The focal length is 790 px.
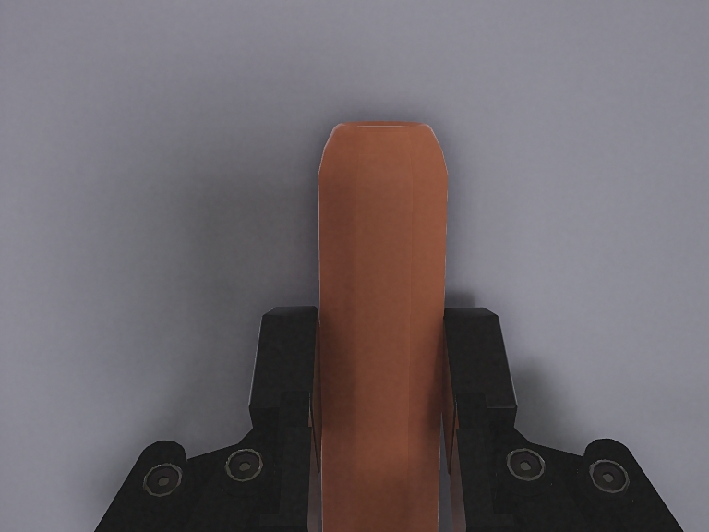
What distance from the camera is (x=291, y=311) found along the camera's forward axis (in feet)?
0.384

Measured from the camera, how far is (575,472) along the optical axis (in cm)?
10.1

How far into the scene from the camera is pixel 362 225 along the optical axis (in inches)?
4.31

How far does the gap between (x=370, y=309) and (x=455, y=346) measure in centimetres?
1.3

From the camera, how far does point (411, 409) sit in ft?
0.382

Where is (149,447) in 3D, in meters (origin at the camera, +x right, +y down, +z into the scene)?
(-0.026, 0.023, 0.100)

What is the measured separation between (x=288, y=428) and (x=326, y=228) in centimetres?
2.9

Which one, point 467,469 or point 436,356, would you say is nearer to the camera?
point 467,469

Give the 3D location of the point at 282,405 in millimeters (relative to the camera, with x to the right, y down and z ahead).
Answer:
(-10, 18, 104)

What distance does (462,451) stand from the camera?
0.327 ft

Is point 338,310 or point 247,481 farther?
point 338,310

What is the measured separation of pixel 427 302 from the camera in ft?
0.377

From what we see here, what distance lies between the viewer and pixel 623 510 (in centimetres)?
9.4

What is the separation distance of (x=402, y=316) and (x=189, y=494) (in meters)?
0.038

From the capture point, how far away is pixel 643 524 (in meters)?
0.092

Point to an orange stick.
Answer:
[371, 268]

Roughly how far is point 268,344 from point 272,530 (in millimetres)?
28
